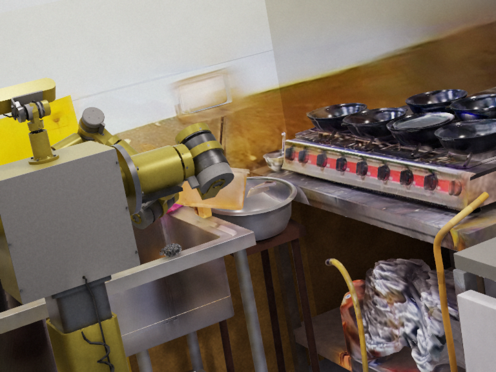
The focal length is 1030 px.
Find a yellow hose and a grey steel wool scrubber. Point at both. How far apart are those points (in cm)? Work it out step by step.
Yellow hose: at (483, 196), depth ≈ 269.6 cm
Grey steel wool scrubber: at (172, 248), depth ≈ 287.5 cm
Offset in the image plane ≈ 84.2 cm
Depth offset = 287.5 − 269.6 = 17.9 cm
Total distance = √(offset in the image plane² + depth offset²) = √(84.2² + 17.9²) = 86.1 cm
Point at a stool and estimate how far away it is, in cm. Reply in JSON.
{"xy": [286, 235], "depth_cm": 329.0}
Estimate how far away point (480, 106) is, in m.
3.25
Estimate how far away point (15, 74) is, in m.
3.15
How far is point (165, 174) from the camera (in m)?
2.49
